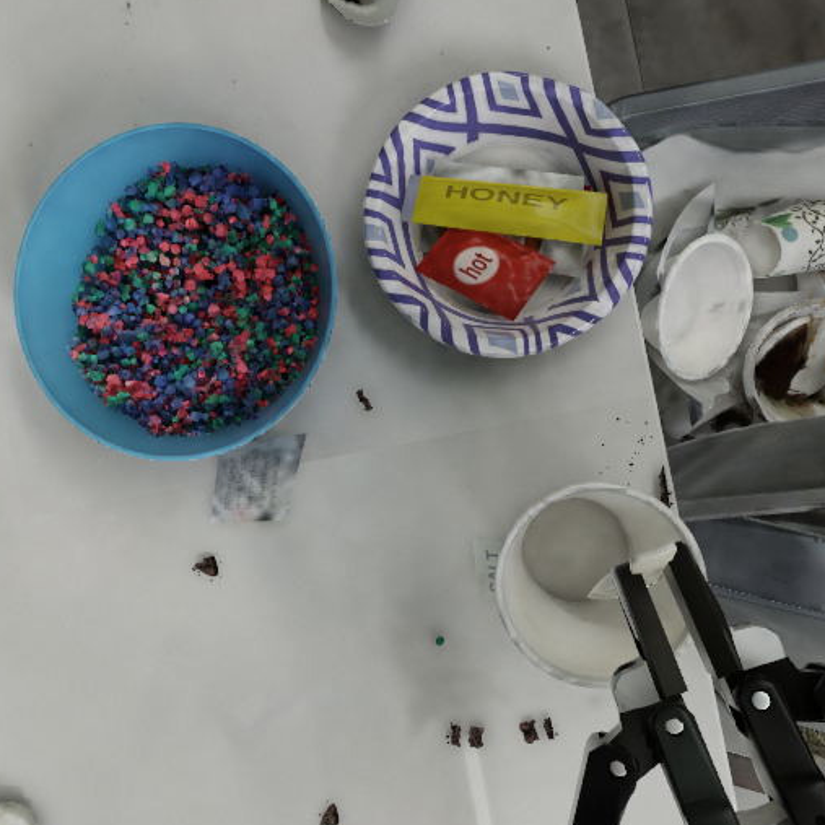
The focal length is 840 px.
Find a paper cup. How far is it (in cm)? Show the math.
Position in the image: (817, 241)
Edge pixels: (794, 206), (802, 271)
Span in pixels = √((802 - 794)² + (271 - 206)²) = 65 px
Real span ≈ 7.1 cm
Depth = focal length × real span / span in pixels = 840 × 7.1 / 65 = 91.8 cm
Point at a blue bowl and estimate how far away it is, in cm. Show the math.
Position in the image: (191, 145)
Edge pixels: (57, 409), (293, 174)
Span in pixels = √((293 - 57)² + (409 - 174)²) = 333 px
Real span ≈ 17.7 cm
Depth = focal length × real span / span in pixels = 840 × 17.7 / 333 = 44.6 cm
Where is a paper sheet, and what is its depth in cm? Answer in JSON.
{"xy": [703, 155], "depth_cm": 84.1}
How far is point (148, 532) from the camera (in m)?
0.51
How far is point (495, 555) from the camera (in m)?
0.48
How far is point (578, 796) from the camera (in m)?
0.23
